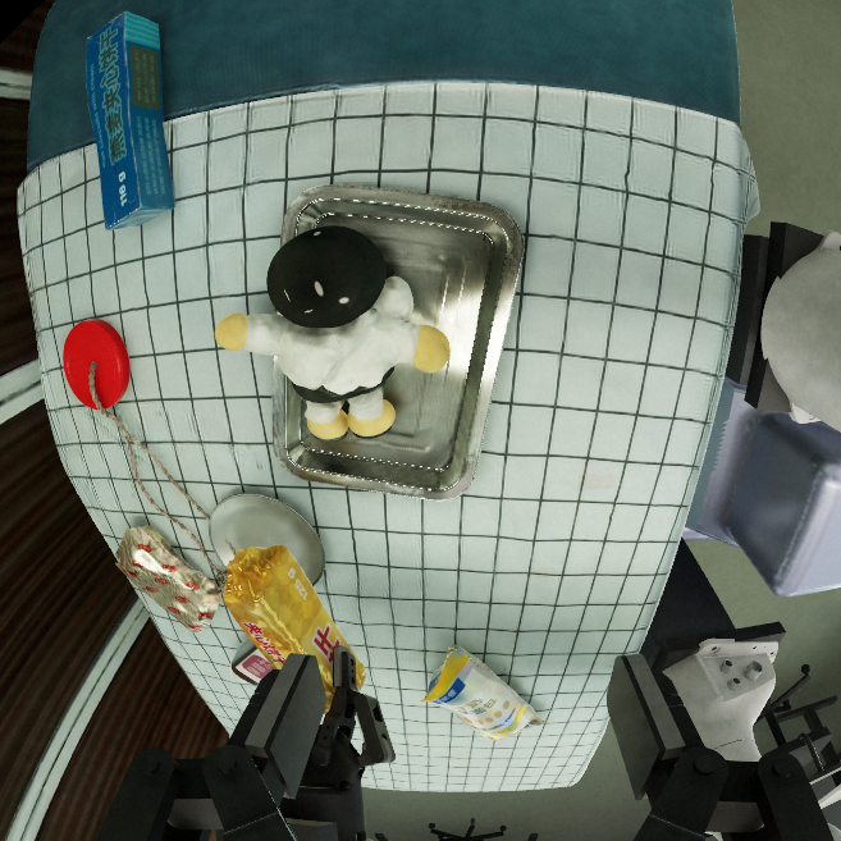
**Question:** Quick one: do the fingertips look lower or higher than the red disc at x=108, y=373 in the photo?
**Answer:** Lower

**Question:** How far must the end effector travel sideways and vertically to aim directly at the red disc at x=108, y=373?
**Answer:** Left by 13.6 inches; up by 3.6 inches

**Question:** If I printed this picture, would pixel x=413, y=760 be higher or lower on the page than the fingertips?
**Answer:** Lower

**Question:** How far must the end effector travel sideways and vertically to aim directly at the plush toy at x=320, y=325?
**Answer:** Left by 3.8 inches; up by 4.1 inches

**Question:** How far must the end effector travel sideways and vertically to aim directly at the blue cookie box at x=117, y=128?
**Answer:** Left by 10.6 inches; up by 11.5 inches

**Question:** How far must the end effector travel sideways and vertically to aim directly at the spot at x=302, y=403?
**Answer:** Left by 5.6 inches; up by 1.6 inches

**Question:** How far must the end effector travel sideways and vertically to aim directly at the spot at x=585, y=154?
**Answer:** Right by 3.4 inches; up by 9.5 inches

